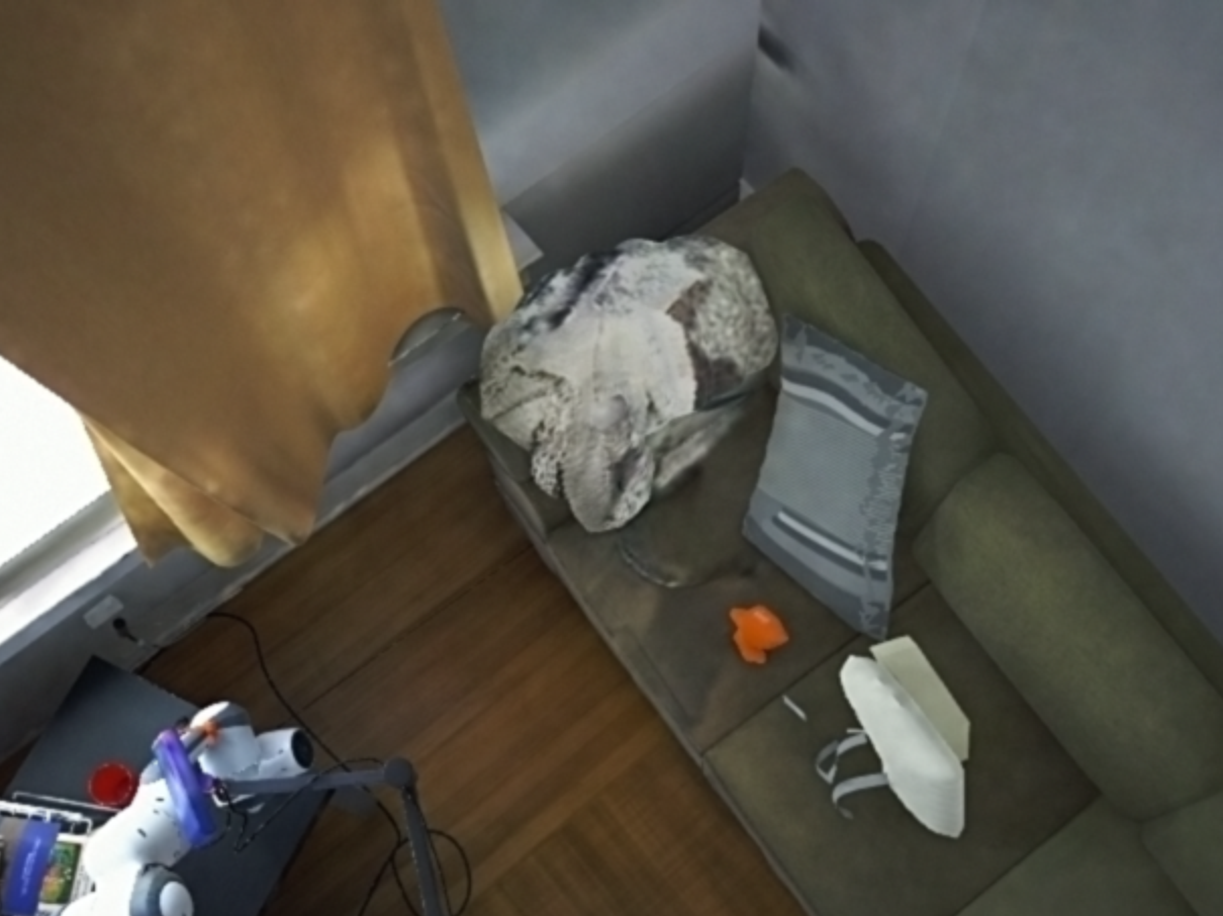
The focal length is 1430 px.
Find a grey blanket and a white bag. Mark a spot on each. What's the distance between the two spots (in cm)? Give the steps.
Grey blanket: at (623, 362), depth ≈ 269.6 cm
White bag: at (941, 775), depth ≈ 252.1 cm
Gap in the image plane ≈ 94.0 cm
Depth gap = 269.6 - 252.1 = 17.5 cm
Distance = sqrt(gap in the image plane^2 + depth gap^2) = sqrt(94.0^2 + 17.5^2) = 95.6 cm
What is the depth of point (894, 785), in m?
2.746
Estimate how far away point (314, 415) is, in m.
2.551
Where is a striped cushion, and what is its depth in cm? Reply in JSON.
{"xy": [837, 460], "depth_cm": 271.3}
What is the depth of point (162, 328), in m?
1.812
